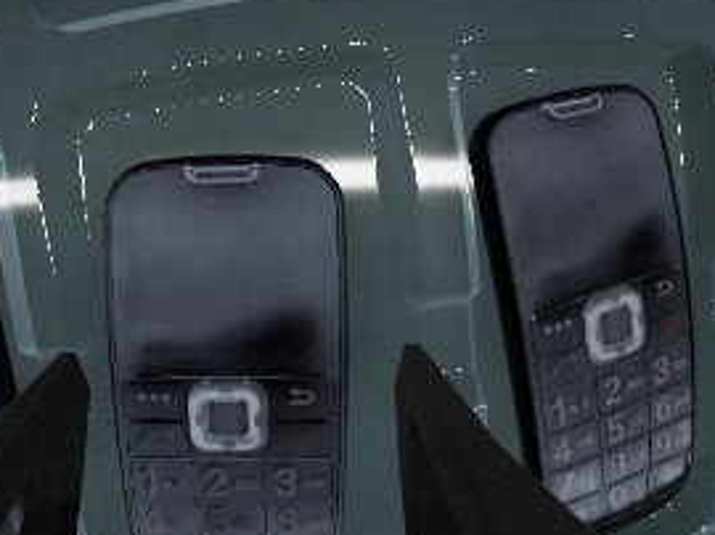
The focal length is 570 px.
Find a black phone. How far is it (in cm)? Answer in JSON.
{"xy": [218, 480], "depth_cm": 12.5}
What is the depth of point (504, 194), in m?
0.118
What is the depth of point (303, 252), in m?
0.119
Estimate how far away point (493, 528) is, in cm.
6.2
